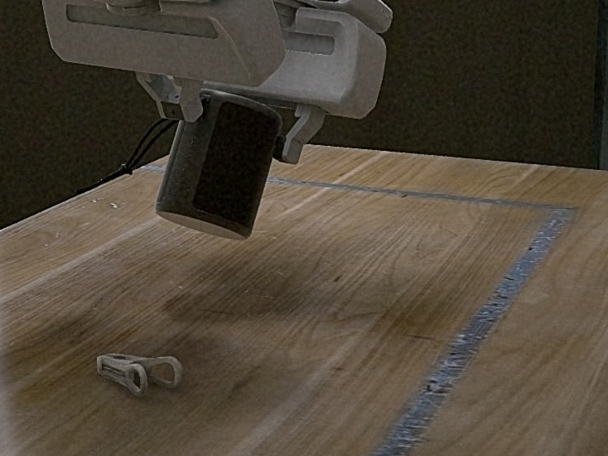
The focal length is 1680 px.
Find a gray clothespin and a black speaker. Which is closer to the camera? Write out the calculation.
Gray clothespin: at (116, 368), depth ≈ 112.5 cm
Black speaker: at (206, 152), depth ≈ 129.0 cm
Depths: 112.5 < 129.0
Answer: gray clothespin
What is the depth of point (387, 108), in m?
3.20
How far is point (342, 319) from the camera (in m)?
1.28
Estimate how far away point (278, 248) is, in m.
1.50
